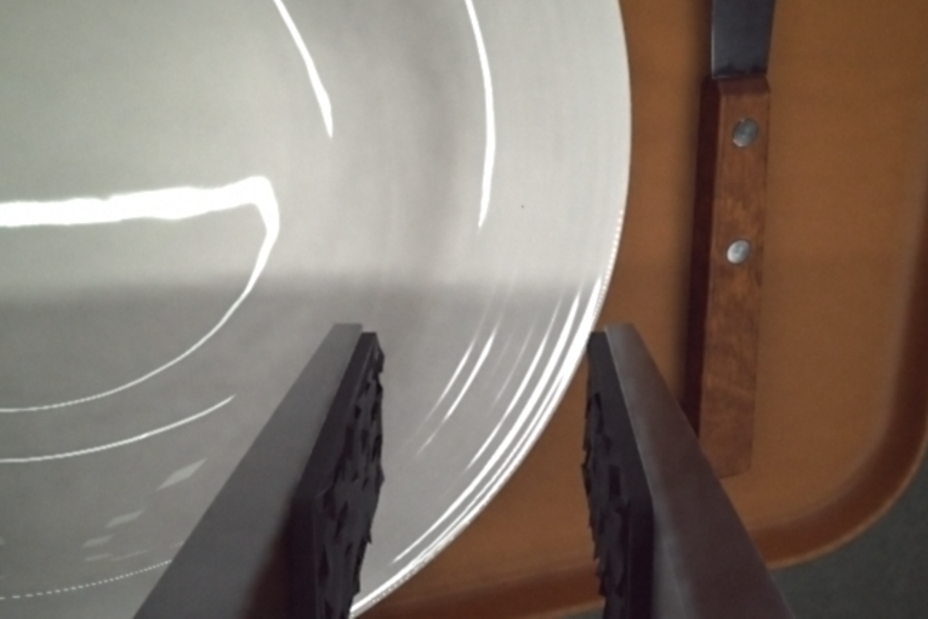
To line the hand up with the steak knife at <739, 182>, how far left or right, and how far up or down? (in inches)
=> Right 2.0 inches, up 0.6 inches.
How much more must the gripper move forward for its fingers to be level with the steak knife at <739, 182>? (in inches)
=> 3.5 inches.
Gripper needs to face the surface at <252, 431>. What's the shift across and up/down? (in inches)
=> Left 1.9 inches, down 1.2 inches.
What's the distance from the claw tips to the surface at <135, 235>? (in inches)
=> 3.4 inches.
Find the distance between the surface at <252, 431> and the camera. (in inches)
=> 8.7 inches.
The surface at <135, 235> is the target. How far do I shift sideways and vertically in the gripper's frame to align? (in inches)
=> Left 2.5 inches, up 0.4 inches.
